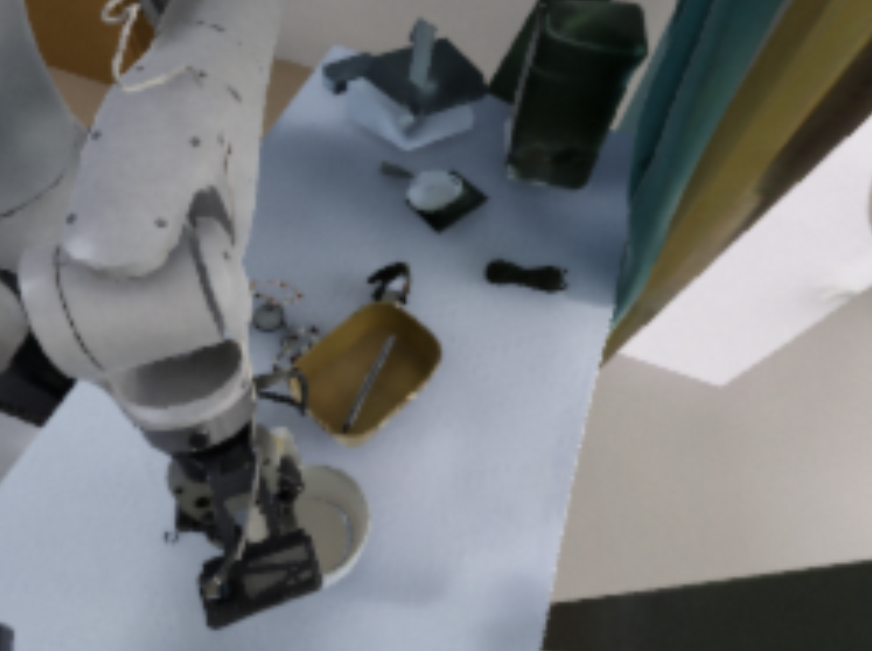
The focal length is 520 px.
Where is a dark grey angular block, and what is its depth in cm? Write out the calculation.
Location: (443, 85)
Edges: (396, 49), (454, 108)
Apparent size = √((454 − 396)² + (108 − 49)²) = 83 px
Physical size ≈ 12.4 cm
Depth = focal length × physical size / apparent size = 520 × 12.4 / 83 = 77.7 cm
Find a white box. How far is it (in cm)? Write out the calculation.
Location: (362, 99)
Edges: (347, 104), (455, 132)
Apparent size = √((455 − 347)² + (132 − 104)²) = 112 px
Physical size ≈ 18.4 cm
Depth = focal length × physical size / apparent size = 520 × 18.4 / 112 = 85.4 cm
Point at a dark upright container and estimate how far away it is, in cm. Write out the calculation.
Location: (555, 99)
Edges: (522, 76), (619, 104)
Apparent size = √((619 − 522)² + (104 − 76)²) = 101 px
Physical size ≈ 13.7 cm
Depth = focal length × physical size / apparent size = 520 × 13.7 / 101 = 70.5 cm
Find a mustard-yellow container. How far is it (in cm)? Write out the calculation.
Location: (337, 355)
Edges: (329, 332), (402, 405)
Apparent size = √((402 − 329)² + (405 − 332)²) = 103 px
Physical size ≈ 12.4 cm
Depth = focal length × physical size / apparent size = 520 × 12.4 / 103 = 62.6 cm
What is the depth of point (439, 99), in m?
0.817
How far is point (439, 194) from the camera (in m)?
0.757
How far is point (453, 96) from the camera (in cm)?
82.6
